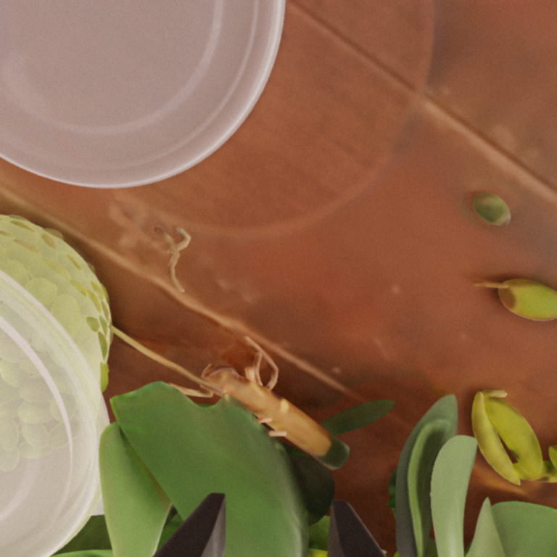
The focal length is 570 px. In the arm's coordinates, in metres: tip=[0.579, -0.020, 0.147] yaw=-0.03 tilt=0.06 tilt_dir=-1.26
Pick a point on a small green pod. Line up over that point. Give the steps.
Small green pod: at (534, 304)
Going straight down, the gripper lands at: (283, 289)
Offset right in the picture ≈ 0.090 m
Offset up in the picture ≈ 0.001 m
Picture right, in the arm's axes = (cos(yaw), sin(yaw)) = (cos(-0.03), sin(-0.03)) = (1.000, -0.030)
Picture up, in the arm's axes = (-sin(yaw), cos(yaw)) = (0.030, 1.000)
Move = offset right × picture right + offset up × picture up = 0.090 × (1.000, -0.030) + 0.001 × (0.030, 1.000) = (0.090, -0.002) m
Target = tip + move = (0.579, -0.020) + (0.090, -0.002) = (0.669, -0.022) m
Length of the move = √(0.090² + (-0.002)²) = 0.090 m
Lined up already (within 0.02 m)? 0.090 ≥ 0.02, so no
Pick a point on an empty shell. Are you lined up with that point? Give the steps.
Empty shell: at (484, 439)
Going straight down, the gripper lands at: (283, 289)
Offset right in the picture ≈ 0.083 m
Offset up in the picture ≈ -0.061 m
Picture right, in the arm's axes = (cos(yaw), sin(yaw)) = (cos(-0.03), sin(-0.03)) = (1.000, -0.030)
Picture up, in the arm's axes = (-sin(yaw), cos(yaw)) = (0.030, 1.000)
Move = offset right × picture right + offset up × picture up = 0.083 × (1.000, -0.030) + (-0.061) × (0.030, 1.000) = (0.081, -0.063) m
Target = tip + move = (0.579, -0.020) + (0.081, -0.063) = (0.660, -0.083) m
Length of the move = √(0.081² + (-0.063)²) = 0.103 m
Lined up (within 0.02 m)? 0.103 ≥ 0.02, so no
